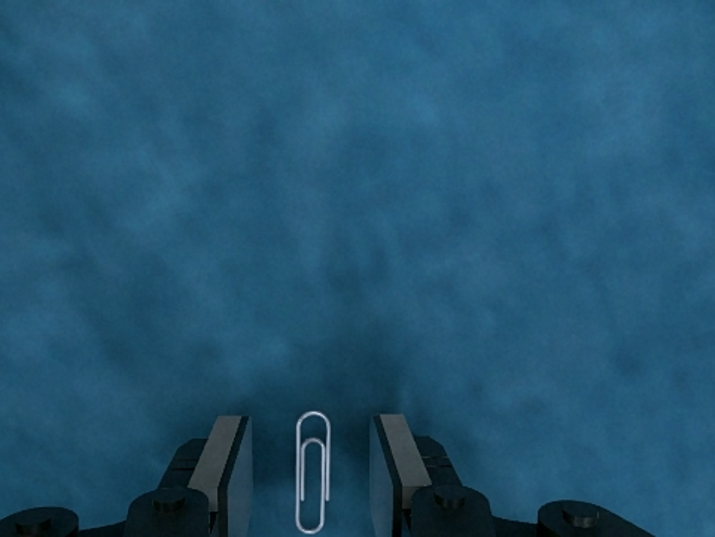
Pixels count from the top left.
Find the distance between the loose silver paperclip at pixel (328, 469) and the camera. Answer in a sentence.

In camera coordinates, the loose silver paperclip at pixel (328, 469) has a depth of 158 millimeters.

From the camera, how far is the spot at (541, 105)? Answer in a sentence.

The spot at (541, 105) is at a depth of 151 millimeters.

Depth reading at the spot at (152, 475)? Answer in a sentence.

Along the camera's viewing axis, the spot at (152, 475) is 157 millimeters out.

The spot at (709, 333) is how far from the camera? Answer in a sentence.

Seen from the camera, the spot at (709, 333) lies at a depth of 161 millimeters.

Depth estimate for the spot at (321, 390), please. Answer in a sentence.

Measured from the camera, the spot at (321, 390) is 157 millimeters away.

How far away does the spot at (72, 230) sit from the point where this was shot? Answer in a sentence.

The range from the camera to the spot at (72, 230) is 148 millimeters.

